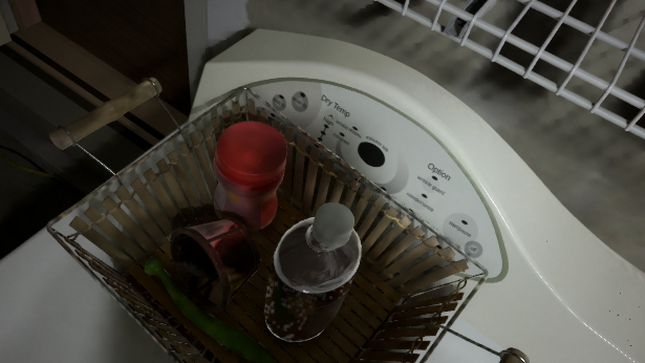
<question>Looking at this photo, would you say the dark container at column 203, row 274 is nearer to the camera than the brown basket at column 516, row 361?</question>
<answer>No</answer>
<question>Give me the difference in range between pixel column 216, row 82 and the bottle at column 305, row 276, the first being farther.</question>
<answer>Roughly 228 millimeters</answer>
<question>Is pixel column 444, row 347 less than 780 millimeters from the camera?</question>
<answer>Yes</answer>
